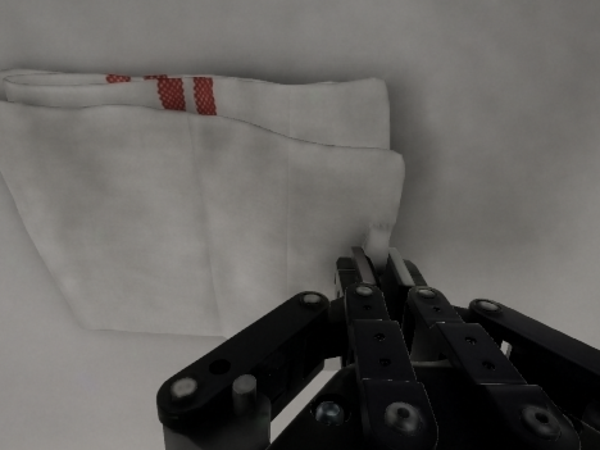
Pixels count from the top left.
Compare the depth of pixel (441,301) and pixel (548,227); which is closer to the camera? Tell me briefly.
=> Pixel (441,301), it seems.
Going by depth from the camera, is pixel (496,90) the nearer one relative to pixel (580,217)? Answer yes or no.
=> yes
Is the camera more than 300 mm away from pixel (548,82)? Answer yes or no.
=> no
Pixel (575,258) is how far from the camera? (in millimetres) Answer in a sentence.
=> Its depth is about 206 mm.
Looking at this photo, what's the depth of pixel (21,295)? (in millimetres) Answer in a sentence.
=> It's roughly 219 mm from the lens.
